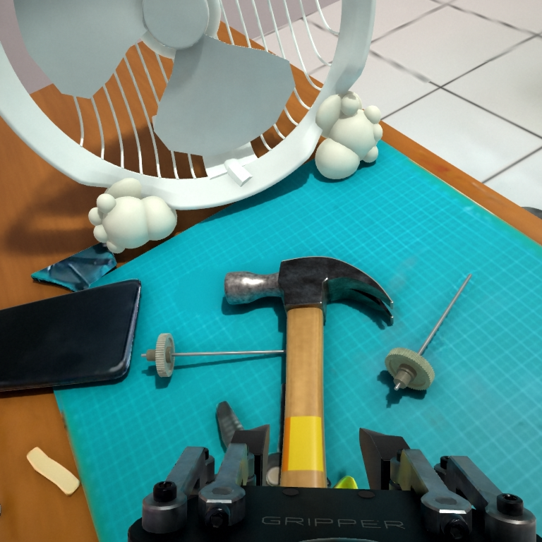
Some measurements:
(1) Lateral shift needed to align the end effector with the black phone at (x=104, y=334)?
Options: left by 0.135 m | right by 0.135 m
Solution: left by 0.135 m
(2) In the wrist cam, what up/down offset separates the end effector's pointing axis from the black phone?
Options: up by 0.035 m | down by 0.035 m
Solution: up by 0.035 m
(3) My fingers need to get to the small cream strip at (x=37, y=456). Left or right, up or down, forward or back, by how much each?
Options: right by 0.161 m / up by 0.033 m / forward by 0.055 m | right by 0.161 m / down by 0.033 m / forward by 0.055 m | left by 0.161 m / up by 0.033 m / forward by 0.055 m | left by 0.161 m / down by 0.033 m / forward by 0.055 m
Solution: left by 0.161 m / down by 0.033 m / forward by 0.055 m
(4) how far till the fingertips are even with the black phone
Options: 0.238 m | 0.145 m | 0.390 m | 0.088 m
Solution: 0.088 m
